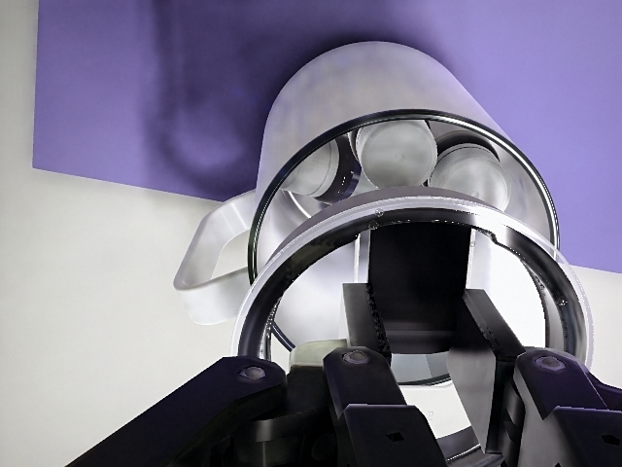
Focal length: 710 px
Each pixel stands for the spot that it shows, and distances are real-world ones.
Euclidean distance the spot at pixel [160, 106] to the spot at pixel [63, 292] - 9.7 cm
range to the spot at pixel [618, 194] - 29.2 cm
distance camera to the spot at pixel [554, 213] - 18.6 cm
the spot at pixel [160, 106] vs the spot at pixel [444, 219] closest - the spot at pixel [444, 219]
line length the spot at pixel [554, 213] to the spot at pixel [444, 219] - 5.0 cm
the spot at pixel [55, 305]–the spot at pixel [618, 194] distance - 24.4 cm
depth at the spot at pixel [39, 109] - 27.2 cm
